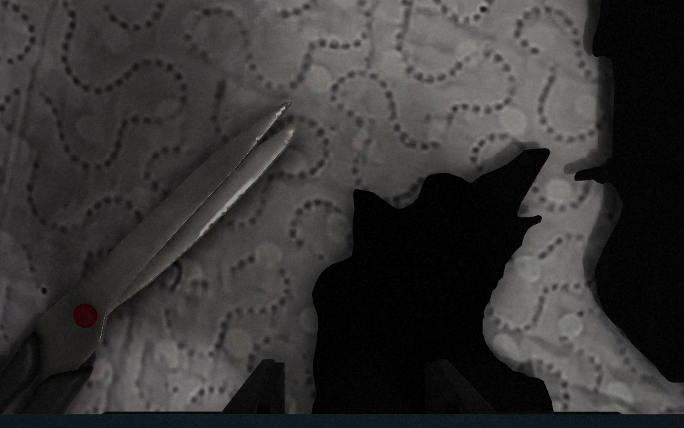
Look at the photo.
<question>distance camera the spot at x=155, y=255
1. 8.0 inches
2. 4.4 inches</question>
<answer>1.</answer>
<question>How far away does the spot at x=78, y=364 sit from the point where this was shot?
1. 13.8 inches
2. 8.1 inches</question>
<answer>2.</answer>
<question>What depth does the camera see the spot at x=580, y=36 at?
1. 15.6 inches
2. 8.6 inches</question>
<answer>2.</answer>
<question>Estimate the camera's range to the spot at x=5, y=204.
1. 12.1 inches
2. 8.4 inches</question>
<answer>2.</answer>
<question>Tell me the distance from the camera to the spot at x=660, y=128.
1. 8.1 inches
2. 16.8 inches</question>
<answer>1.</answer>
